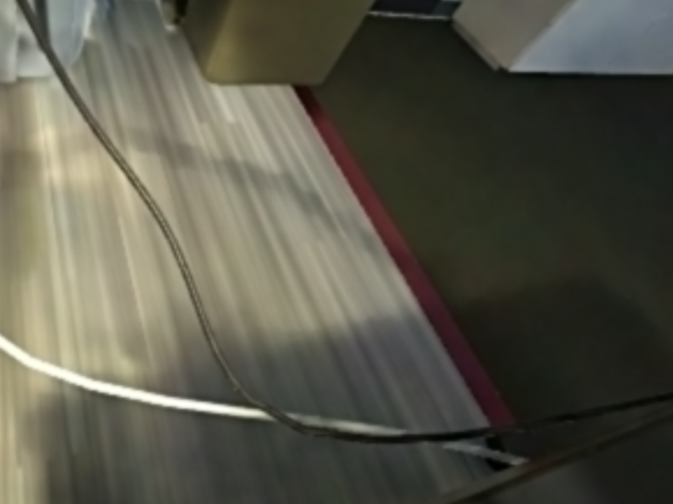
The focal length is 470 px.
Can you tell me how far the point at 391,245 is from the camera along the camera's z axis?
1422mm

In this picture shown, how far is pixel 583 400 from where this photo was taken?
56.93 inches

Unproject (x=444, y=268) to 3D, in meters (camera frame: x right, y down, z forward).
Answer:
(0.248, 0.025, 1.477)

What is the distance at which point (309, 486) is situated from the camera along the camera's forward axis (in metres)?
0.98

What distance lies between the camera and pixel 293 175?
4.580ft

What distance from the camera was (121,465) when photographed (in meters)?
0.81

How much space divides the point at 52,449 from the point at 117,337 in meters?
0.23

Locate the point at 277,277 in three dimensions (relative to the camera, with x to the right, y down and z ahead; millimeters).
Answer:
(-165, 55, 1180)

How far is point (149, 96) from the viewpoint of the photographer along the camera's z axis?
1.29 meters

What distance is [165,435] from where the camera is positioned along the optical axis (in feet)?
2.86

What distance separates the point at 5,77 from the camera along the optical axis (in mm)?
1029

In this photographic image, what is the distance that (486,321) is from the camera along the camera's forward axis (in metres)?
1.44

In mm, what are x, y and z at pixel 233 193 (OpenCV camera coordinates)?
(-293, -161, 1248)
